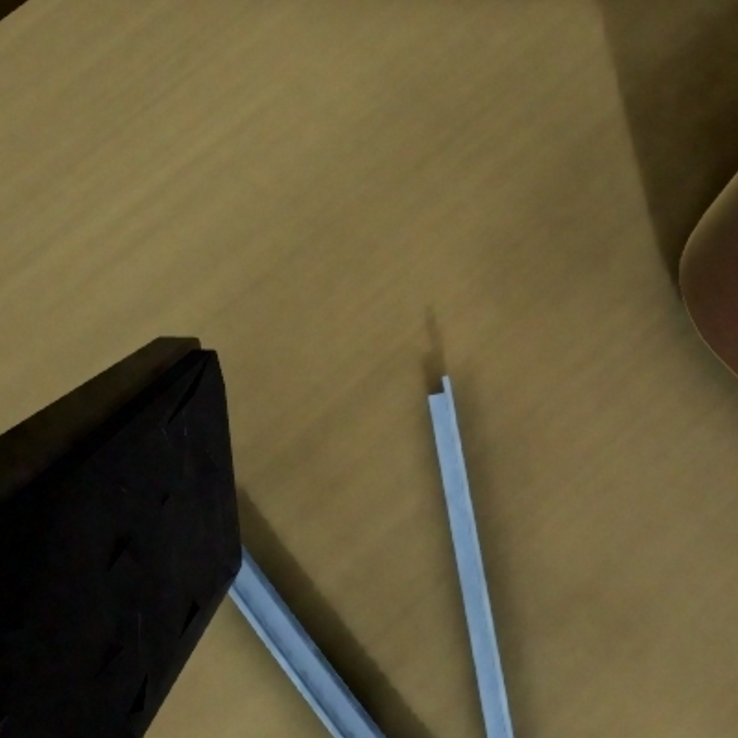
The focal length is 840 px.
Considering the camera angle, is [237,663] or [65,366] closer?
[237,663]

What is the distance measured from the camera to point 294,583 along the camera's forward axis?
8.61 inches

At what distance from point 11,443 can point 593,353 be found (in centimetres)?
18.4

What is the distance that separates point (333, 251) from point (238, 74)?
6.2cm

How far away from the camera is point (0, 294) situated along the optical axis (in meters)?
0.247

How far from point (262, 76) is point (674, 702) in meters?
0.207

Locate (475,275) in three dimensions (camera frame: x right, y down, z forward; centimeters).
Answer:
(3.0, -2.6, 23.2)

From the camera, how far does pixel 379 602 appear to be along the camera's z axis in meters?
0.215

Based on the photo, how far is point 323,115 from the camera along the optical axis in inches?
9.78

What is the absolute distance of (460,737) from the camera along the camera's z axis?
0.672 feet

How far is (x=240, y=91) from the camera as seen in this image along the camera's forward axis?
0.253 meters

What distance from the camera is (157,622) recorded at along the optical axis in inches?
2.68

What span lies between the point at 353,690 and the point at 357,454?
0.060 meters

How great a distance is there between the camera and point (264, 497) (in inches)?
8.86

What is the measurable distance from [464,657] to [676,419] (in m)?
0.084

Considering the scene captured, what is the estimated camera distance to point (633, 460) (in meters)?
0.215

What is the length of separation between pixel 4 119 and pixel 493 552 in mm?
186

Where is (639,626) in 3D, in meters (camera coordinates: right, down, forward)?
(0.069, 0.066, 0.205)

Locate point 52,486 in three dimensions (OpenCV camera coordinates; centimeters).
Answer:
(-1.9, 0.7, 5.5)
